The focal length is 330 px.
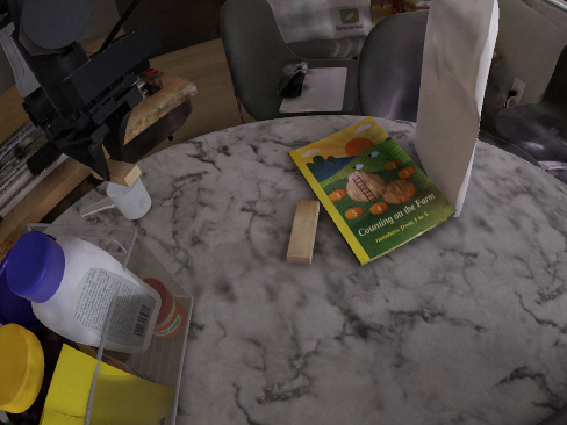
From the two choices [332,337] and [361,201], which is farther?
[361,201]

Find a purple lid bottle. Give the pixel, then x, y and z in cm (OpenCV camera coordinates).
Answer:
[94, 265], at (-11.6, 3.2, 17.6)

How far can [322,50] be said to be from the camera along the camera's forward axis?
1.280m

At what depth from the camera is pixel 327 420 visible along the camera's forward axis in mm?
237

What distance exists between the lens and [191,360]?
0.285m

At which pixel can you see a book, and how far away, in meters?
(400,197), 0.358 meters

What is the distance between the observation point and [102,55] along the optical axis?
0.660 feet

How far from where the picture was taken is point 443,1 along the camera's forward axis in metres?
0.246

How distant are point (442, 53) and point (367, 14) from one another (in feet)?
4.011

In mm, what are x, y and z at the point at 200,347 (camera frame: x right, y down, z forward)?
(-83, 131, 293)

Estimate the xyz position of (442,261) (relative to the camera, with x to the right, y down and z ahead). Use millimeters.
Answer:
(167, 53, 313)

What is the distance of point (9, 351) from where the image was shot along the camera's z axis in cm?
13.3

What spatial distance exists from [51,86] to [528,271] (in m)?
0.522

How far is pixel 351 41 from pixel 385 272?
51.71 inches

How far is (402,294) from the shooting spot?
11.77 inches

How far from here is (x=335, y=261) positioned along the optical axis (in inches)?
13.12

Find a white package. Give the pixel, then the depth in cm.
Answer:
(446,63), 26.5 cm

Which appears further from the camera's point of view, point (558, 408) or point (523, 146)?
point (523, 146)

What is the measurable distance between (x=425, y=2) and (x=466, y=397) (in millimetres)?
1725

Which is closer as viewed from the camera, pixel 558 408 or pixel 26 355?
pixel 26 355
